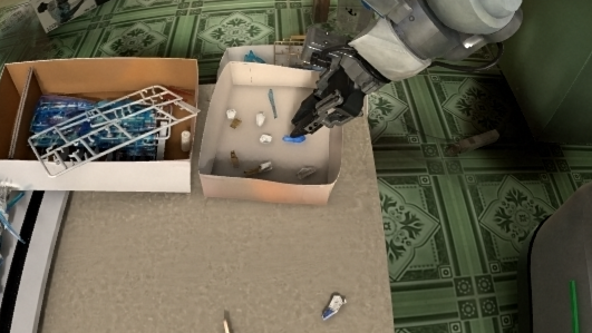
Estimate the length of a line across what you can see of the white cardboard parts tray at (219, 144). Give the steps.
True size ≈ 18.7 cm
Edges: (205, 127), (342, 139)
Apparent size = √((342 − 205)² + (139 − 127)²) = 138 px
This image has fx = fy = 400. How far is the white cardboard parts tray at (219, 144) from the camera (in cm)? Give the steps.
Distance = focal length × true size / apparent size = 400 × 18.7 / 138 = 54.2 cm
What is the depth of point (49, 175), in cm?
40.2
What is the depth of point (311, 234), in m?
0.498
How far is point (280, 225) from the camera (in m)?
0.505
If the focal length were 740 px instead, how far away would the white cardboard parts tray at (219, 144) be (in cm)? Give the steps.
Distance = focal length × true size / apparent size = 740 × 18.7 / 138 = 100.3 cm
